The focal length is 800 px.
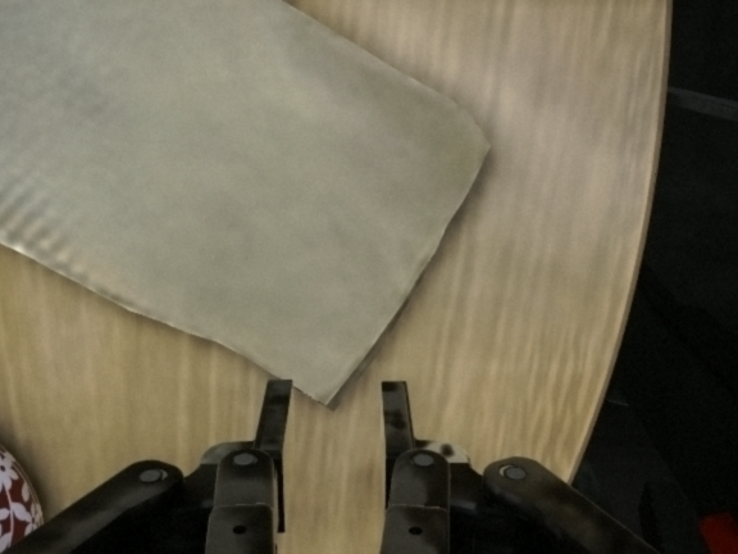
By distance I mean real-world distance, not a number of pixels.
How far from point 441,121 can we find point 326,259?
57mm

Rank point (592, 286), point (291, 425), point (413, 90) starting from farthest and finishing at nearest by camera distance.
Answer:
point (592, 286)
point (413, 90)
point (291, 425)

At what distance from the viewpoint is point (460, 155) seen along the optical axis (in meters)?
0.245

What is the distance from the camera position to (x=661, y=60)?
24.2 centimetres

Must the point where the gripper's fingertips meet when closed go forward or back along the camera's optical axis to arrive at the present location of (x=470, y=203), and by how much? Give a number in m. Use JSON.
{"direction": "forward", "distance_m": 0.039}

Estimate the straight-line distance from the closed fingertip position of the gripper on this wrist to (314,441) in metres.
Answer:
0.071

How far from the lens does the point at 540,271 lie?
0.263 metres

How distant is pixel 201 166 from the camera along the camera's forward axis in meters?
0.250

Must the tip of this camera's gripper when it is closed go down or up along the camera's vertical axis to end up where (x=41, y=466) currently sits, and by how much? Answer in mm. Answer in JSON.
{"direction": "down", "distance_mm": 31}

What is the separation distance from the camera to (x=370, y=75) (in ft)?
0.787

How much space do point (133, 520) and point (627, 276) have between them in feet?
0.578

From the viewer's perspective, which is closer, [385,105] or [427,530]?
[427,530]

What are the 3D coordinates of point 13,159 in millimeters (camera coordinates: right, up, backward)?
(-112, 37, -250)

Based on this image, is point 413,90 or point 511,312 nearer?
point 413,90

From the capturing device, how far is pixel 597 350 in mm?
272

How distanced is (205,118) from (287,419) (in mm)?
102

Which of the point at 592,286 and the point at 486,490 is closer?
the point at 486,490

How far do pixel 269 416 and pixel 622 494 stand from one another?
1040mm

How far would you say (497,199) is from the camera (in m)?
0.256

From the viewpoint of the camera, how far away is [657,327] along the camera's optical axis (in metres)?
0.552

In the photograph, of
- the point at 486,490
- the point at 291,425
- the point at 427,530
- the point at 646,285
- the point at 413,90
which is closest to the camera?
the point at 427,530

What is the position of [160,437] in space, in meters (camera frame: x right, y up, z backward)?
(-0.074, -0.057, -0.285)

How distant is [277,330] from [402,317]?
4.2 cm

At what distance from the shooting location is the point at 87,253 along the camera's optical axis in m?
0.259

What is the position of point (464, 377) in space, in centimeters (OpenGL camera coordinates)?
(3.3, -3.5, -27.6)

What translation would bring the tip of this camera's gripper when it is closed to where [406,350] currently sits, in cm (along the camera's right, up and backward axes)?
(2.2, 1.2, -5.6)

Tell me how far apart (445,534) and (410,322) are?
13.1cm
